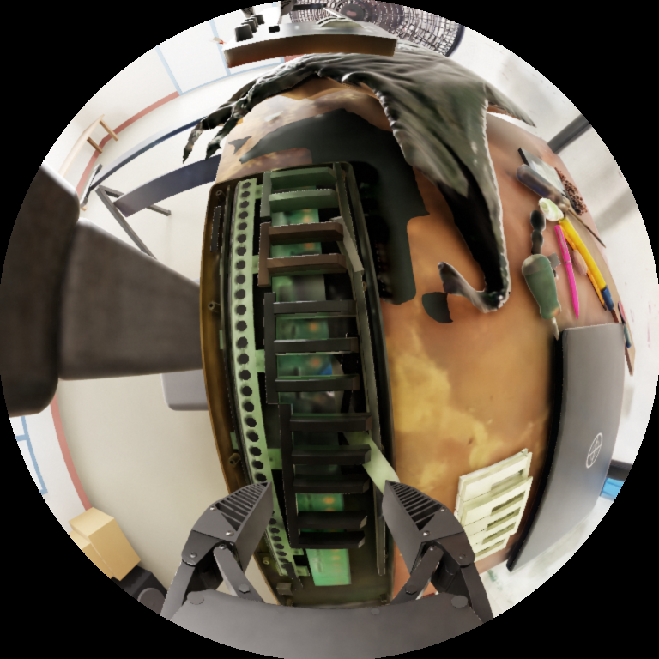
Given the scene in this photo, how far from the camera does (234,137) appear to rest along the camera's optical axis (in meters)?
0.188

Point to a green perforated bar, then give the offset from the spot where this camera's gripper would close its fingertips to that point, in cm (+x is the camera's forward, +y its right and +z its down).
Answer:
(255, 450), offset (1.2, -5.3, -2.3)

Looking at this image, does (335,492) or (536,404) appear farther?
(536,404)

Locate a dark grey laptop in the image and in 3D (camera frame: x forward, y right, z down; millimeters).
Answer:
[575,365], at (136, 255, 37)

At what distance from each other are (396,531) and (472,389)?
12.5 centimetres

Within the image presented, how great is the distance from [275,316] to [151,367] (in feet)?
0.793

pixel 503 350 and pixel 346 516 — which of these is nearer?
pixel 346 516

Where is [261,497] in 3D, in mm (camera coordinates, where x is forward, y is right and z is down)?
(101, -38, 95)

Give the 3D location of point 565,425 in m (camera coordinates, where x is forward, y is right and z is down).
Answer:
(0.130, 0.243, 0.099)

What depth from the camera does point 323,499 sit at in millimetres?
134

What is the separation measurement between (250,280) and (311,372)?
0.258ft

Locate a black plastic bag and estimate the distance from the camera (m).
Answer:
[432,131], 0.122 m

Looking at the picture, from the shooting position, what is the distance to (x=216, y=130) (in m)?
1.071

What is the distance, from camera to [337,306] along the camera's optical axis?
134 mm

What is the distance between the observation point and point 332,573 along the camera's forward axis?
12.4 centimetres

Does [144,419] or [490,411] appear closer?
[490,411]

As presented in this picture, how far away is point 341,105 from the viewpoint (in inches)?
7.63

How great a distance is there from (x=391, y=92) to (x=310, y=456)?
0.269 meters

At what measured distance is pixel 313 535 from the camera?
0.125 meters

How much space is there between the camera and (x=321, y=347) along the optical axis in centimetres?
13.1
